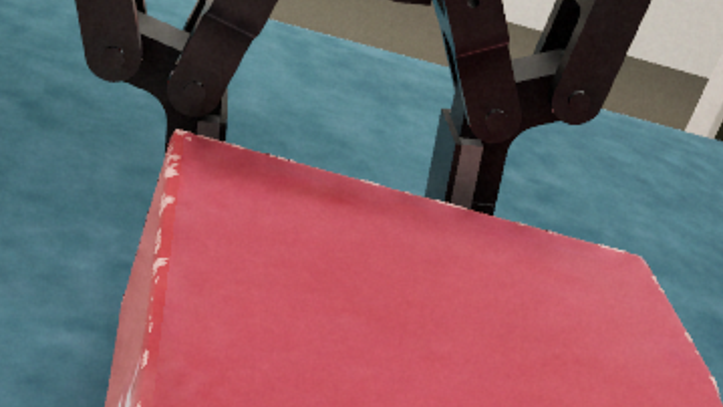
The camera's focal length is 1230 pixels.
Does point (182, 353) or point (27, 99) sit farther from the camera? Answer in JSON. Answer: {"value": "point (27, 99)"}
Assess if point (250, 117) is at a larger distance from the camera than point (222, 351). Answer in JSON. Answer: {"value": true}
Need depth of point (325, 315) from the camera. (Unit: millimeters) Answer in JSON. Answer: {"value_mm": 216}
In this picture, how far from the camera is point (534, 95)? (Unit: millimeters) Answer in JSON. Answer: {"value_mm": 283}
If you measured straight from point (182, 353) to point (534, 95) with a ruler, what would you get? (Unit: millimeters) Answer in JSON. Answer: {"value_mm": 124}
